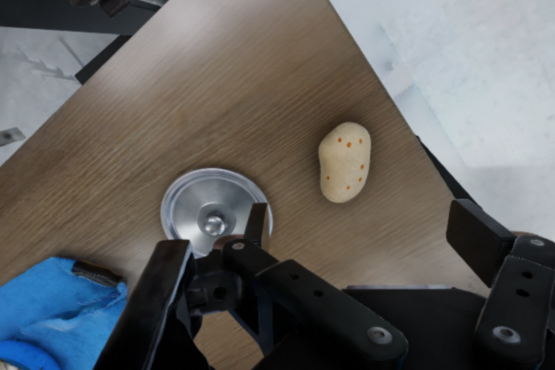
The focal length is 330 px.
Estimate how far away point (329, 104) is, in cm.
25.5
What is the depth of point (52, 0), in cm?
38.3
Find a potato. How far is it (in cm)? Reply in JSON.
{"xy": [350, 140], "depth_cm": 23.4}
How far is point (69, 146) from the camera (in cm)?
27.8
